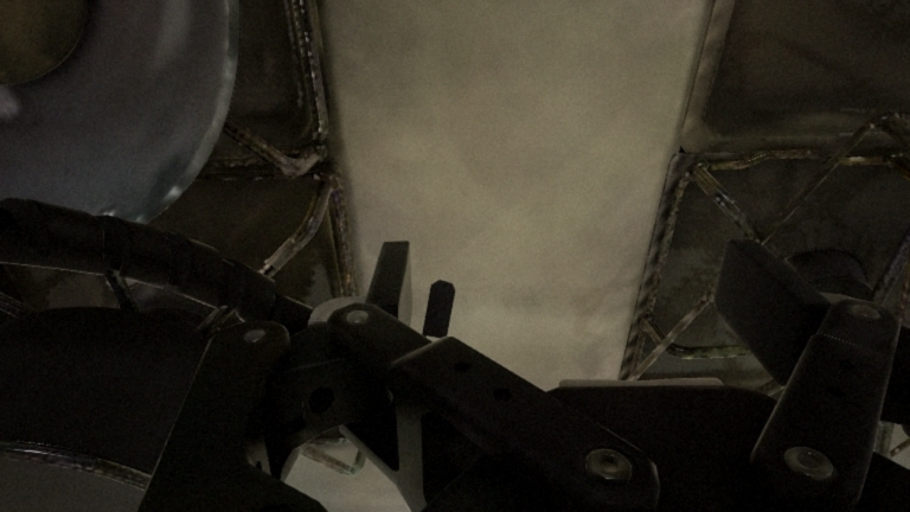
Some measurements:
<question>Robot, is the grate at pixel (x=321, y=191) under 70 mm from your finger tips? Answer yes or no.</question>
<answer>no</answer>
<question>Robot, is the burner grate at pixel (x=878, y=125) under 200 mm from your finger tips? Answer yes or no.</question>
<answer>yes</answer>
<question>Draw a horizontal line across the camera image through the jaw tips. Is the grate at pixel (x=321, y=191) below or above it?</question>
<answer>above</answer>
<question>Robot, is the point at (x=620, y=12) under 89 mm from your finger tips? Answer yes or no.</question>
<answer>no</answer>
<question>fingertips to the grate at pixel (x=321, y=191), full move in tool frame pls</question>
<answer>92 mm to the left / 16 mm down / 107 mm forward</answer>
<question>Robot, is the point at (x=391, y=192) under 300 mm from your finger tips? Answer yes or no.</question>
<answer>yes</answer>
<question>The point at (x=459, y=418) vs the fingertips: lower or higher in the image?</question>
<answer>lower</answer>
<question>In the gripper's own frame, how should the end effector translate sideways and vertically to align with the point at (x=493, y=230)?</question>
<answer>8 mm to the left / 47 mm down</answer>
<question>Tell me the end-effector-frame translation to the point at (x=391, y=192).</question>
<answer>61 mm to the left / 23 mm down / 124 mm forward</answer>
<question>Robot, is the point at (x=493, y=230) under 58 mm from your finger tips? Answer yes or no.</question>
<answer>no</answer>
